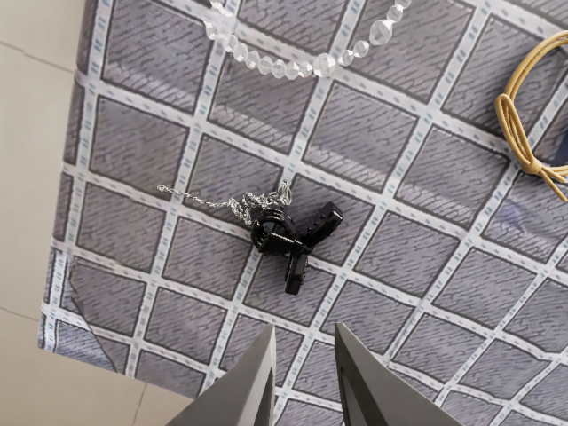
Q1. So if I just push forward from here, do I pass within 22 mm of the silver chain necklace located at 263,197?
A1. no

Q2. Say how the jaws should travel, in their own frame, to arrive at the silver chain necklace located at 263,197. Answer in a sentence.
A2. The fingertips will meet the silver chain necklace located at 263,197 after a gripper-frame move of 19 mm to the left, 48 mm up and 30 mm forward.

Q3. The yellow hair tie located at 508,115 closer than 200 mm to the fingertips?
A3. yes

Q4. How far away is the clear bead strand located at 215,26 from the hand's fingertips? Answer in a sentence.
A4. The gap between the jaw tips and the clear bead strand located at 215,26 is about 121 mm.

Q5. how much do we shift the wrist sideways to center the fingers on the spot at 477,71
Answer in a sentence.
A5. Compared with the fingertips, the spot at 477,71 sits off to the side by 65 mm to the right.

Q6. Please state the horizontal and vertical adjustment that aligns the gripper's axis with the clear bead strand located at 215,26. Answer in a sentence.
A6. In the gripper's own frame, pointing the fingers straight at the clear bead strand located at 215,26 calls for a shift of 34 mm to the left and 113 mm up.

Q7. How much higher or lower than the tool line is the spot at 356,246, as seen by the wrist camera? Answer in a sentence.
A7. The TCP, moving up or down in the tool frame to center on the spot at 356,246, needs to go 24 mm up.

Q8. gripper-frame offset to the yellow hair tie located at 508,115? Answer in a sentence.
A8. In gripper coordinates, the offset from the fingertips to the yellow hair tie located at 508,115 is 78 mm to the right, 82 mm up and 29 mm forward.

